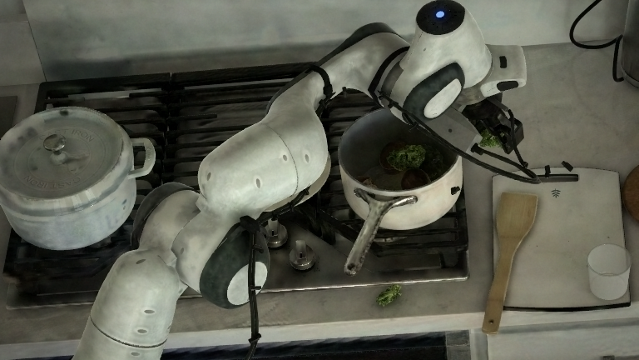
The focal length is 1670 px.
The estimated depth of the large broccoli floret at (412,157) from the camera is 2.76 m.
The camera is separated from point (352,144) by 2.78 m.
The image puts the lidded pot at (97,226) at a depth of 2.74 m.
Looking through the camera, the dutch oven lid at (34,175) is about 2.74 m away.
The z-distance from the camera to point (180,10) is 3.03 m.
Of the translucent plastic cup at (611,286) and point (3,96), the one in front from the camera's view is the translucent plastic cup at (611,286).
The distance between the camera and the hob grate at (115,83) comes out to 3.06 m.
